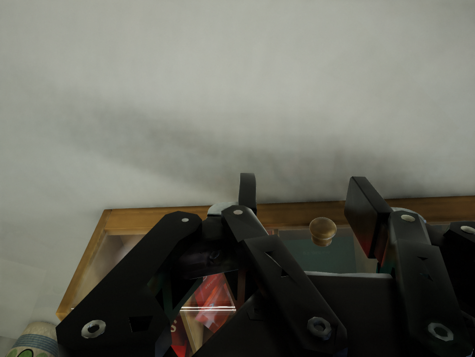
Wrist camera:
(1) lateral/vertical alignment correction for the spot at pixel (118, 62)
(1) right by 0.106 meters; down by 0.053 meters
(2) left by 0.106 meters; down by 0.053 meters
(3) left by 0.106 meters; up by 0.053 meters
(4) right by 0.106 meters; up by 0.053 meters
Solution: (3)
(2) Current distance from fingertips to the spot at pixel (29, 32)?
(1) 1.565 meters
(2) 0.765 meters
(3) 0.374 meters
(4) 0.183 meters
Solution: (4)
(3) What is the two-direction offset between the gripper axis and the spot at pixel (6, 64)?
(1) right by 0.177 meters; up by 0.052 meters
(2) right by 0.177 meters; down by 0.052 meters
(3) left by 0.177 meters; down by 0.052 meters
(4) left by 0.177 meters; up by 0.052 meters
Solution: (4)
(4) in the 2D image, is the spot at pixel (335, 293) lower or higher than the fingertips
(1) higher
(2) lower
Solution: (2)
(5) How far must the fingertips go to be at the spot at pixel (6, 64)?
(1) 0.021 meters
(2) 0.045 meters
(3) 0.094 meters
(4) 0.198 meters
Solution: (4)
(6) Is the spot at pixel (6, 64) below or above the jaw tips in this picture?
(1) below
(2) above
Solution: (2)
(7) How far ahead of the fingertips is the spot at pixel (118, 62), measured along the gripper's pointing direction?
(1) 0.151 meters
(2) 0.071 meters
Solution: (2)
